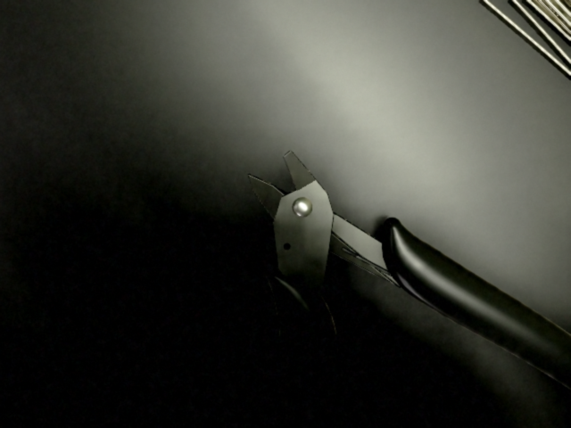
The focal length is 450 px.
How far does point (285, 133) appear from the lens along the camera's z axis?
106mm

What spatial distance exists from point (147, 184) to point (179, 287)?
0.027 meters

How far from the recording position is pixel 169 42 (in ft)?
0.342

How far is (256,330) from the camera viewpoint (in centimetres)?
11.4

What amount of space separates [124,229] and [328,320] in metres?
0.055

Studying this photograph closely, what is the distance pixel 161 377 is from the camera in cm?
11.7

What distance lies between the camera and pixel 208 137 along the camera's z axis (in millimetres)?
107

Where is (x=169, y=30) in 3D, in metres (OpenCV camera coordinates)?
(-0.027, -0.042, 0.104)

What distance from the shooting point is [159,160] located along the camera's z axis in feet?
0.356

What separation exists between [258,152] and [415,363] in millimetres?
66

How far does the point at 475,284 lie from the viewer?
101mm

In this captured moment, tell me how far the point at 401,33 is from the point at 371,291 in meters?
0.061

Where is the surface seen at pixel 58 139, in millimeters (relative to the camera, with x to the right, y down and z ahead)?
(-55, -18, 108)

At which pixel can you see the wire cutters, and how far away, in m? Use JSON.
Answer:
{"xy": [474, 308], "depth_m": 0.101}

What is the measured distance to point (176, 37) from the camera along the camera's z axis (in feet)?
0.341
